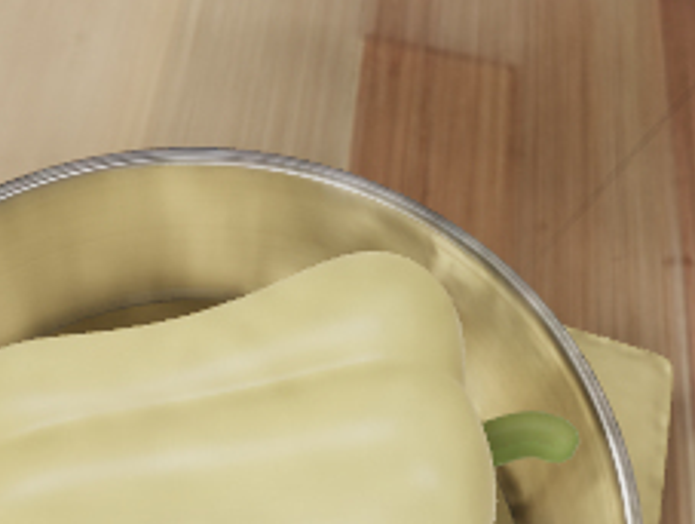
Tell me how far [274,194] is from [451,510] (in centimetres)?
6.0

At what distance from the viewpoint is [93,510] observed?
0.12 m

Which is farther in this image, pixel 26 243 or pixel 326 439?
pixel 26 243

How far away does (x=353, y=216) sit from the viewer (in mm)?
163

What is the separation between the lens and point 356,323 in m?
0.13

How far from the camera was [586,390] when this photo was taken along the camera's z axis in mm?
147

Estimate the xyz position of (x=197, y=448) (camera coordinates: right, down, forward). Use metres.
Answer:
(-0.015, 0.019, 0.123)

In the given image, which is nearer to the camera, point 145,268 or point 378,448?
point 378,448

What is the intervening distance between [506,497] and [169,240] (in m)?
0.06

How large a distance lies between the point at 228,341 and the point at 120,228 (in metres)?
0.04

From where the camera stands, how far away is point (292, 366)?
5.05 inches

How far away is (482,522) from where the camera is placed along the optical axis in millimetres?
122

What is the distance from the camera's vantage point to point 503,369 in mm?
163

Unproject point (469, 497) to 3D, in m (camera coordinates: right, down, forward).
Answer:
(0.013, 0.024, 0.120)

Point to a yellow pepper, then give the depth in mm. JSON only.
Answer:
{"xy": [75, 491], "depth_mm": 121}

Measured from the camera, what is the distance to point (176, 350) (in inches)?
5.19

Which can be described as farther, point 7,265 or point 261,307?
point 7,265
